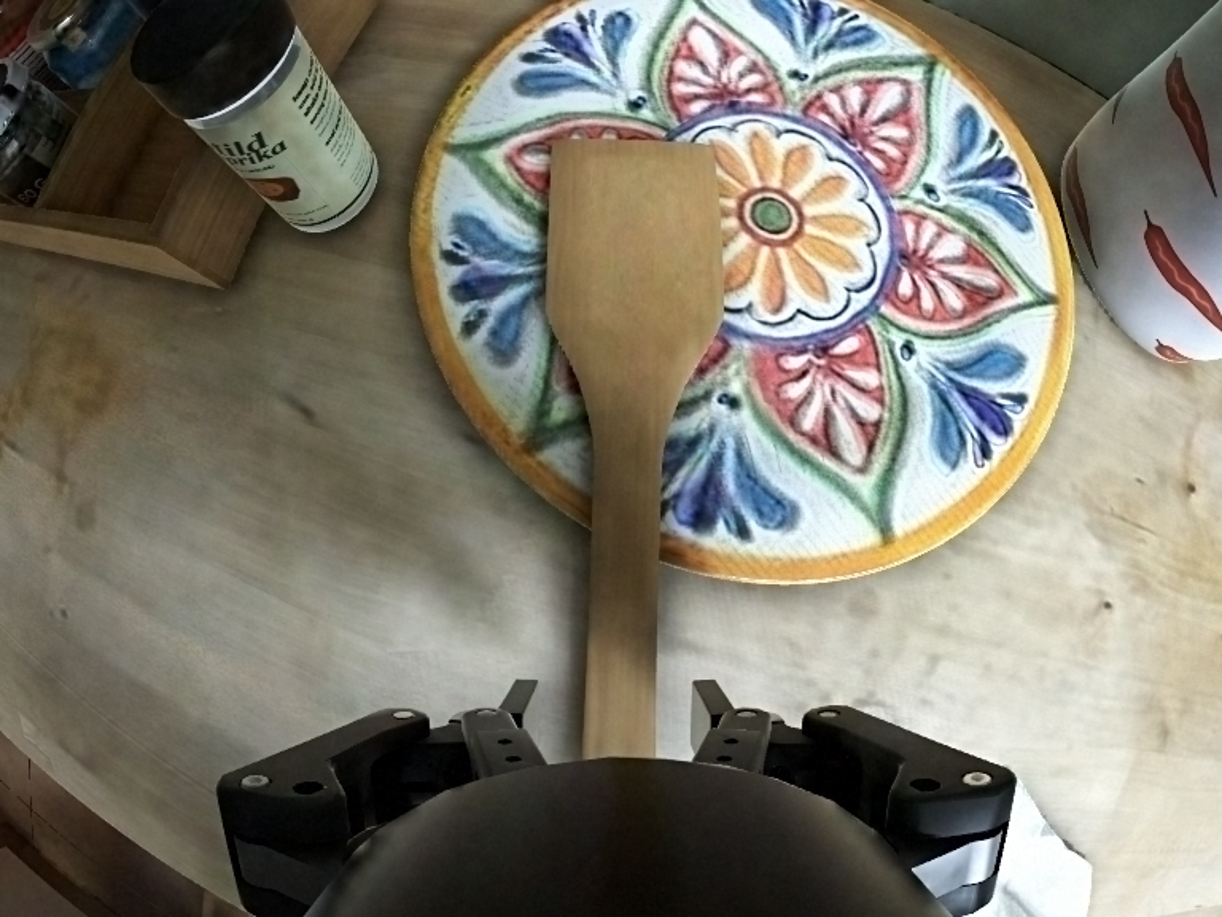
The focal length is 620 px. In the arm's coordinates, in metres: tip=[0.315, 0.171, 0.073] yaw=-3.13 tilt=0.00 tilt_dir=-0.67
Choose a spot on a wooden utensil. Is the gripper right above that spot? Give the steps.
Wooden utensil: pixel (602, 220)
Where the gripper would land: (616, 707)
Gap right in the image ≈ -0.005 m
Gap up in the image ≈ 0.162 m
Image right, in the arm's axes = (cos(yaw), sin(yaw)) = (cos(-3.13), sin(-3.13)) = (-1.000, -0.012)
Image up, in the arm's axes = (-sin(yaw), cos(yaw)) = (0.012, -1.000)
Move = gap right * image right + gap up * image up = -0.005 * (-1.000, -0.012) + 0.162 * (0.012, -1.000) = (0.007, -0.162) m
Target = tip + move = (0.315, 0.171) + (0.007, -0.162) = (0.322, 0.009) m
Distance to move = sqrt(0.007^2 + (-0.162)^2) = 0.162 m
Lined up (within 0.02 m)? 0.162 >= 0.02, so no
